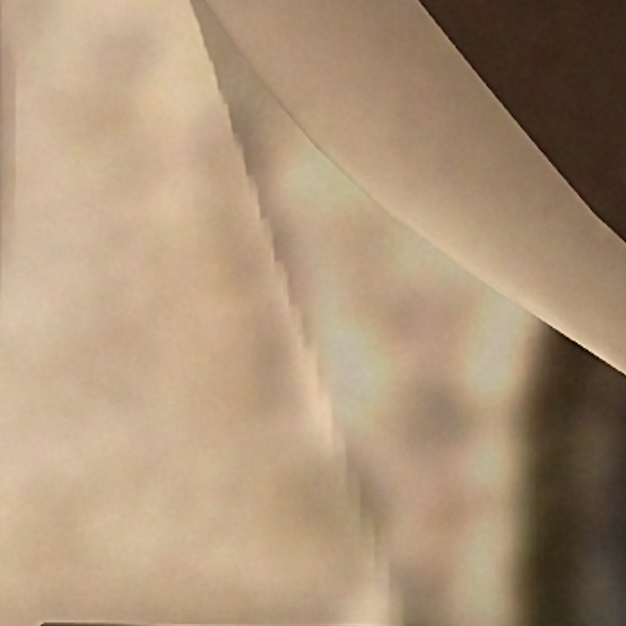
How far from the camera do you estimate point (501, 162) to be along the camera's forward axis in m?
0.021

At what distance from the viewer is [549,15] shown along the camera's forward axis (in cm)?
8.9

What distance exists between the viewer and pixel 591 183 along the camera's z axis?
0.090 meters

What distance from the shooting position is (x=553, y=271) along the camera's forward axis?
0.029 m
